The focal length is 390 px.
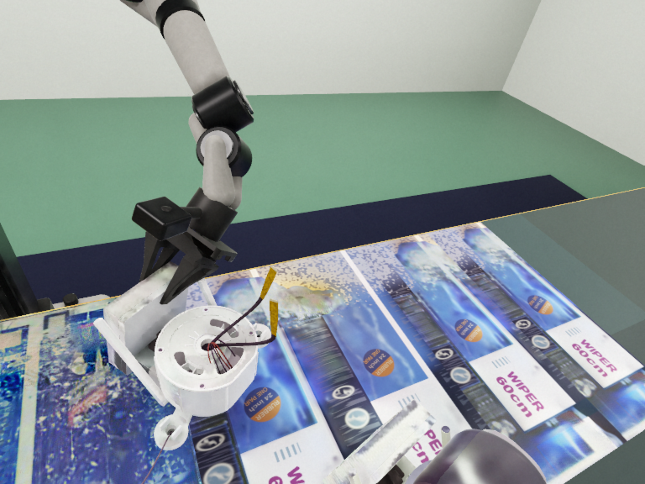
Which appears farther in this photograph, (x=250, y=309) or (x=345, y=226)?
(x=345, y=226)

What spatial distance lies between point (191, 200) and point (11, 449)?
37.8 cm

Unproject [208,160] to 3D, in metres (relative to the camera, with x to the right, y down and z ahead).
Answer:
(-0.134, -0.095, 0.464)

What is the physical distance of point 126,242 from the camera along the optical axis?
5.975 ft

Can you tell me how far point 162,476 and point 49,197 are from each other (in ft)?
6.47

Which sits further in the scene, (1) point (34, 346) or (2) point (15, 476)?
(1) point (34, 346)

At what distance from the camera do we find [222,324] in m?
0.52

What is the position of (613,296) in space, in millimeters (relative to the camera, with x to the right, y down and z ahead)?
(654, 122, 885)

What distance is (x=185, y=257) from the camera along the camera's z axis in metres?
0.46

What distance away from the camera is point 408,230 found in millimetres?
2226

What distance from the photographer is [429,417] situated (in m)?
0.45

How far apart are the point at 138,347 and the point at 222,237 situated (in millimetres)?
1467

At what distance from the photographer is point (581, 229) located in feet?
3.56

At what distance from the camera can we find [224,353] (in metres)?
0.48

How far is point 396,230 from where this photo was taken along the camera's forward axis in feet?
7.25

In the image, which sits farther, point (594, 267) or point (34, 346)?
point (594, 267)

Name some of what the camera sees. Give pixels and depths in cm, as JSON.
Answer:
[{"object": "yellow tipped cable", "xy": [269, 283], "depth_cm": 48.3}, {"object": "white housing", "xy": [199, 386], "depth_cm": 43.6}]

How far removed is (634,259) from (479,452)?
36.96 inches
